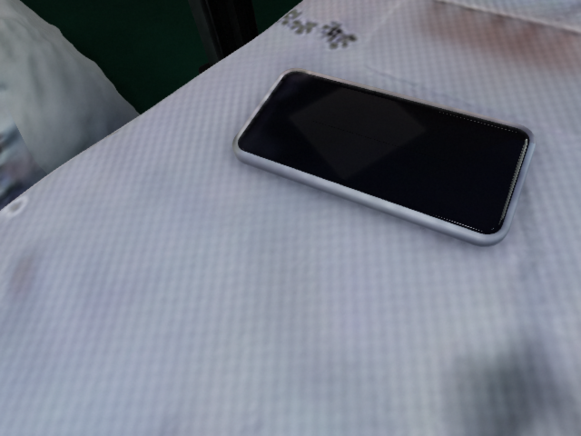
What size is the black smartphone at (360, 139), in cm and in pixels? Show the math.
Real span ≈ 15.8 cm
Endpoints: (257, 105), (520, 192)
Apparent span = √((520 - 257)² + (192 - 105)²) = 277 px
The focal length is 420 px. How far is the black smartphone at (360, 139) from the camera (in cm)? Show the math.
Distance from the camera = focal length · real span / apparent span = 420 · 15.8 / 277 = 24.0 cm
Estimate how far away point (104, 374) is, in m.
0.199
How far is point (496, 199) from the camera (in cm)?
21.2
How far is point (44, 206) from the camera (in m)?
0.259
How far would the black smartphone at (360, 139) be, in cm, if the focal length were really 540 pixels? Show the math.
Distance from the camera = focal length · real span / apparent span = 540 · 15.8 / 277 = 30.8 cm
